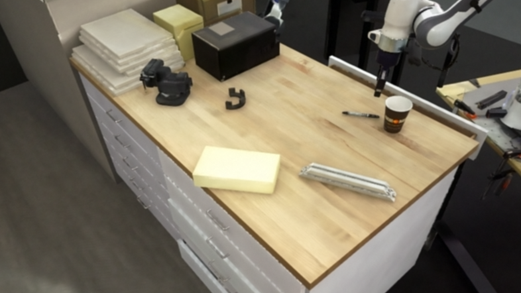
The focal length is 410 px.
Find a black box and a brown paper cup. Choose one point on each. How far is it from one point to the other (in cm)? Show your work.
Black box: at (248, 46), depth ≈ 171.7 cm
Brown paper cup: at (392, 111), depth ≈ 137.6 cm
Gap across the image ≈ 58.3 cm
Depth gap = 171.7 − 137.6 = 34.1 cm
Straight-line distance = √(gap across the image² + depth gap²) = √(58.3² + 34.1²) = 67.5 cm
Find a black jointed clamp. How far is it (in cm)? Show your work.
Location: (170, 88)
Edges: (141, 72), (188, 96)
Size in the image = √((188 − 141)² + (96 − 72)²) = 53 px
Real size ≈ 20.4 cm
Distance = focal length × real size / size in the image = 410 × 20.4 / 53 = 157.8 cm
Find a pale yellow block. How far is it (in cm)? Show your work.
Location: (240, 167)
Edges: (196, 165), (277, 175)
Size in the image = √((277 − 196)² + (175 − 165)²) = 82 px
Real size ≈ 26.1 cm
Distance = focal length × real size / size in the image = 410 × 26.1 / 82 = 130.5 cm
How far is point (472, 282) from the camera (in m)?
1.881
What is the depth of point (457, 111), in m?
1.697
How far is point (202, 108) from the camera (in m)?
1.611
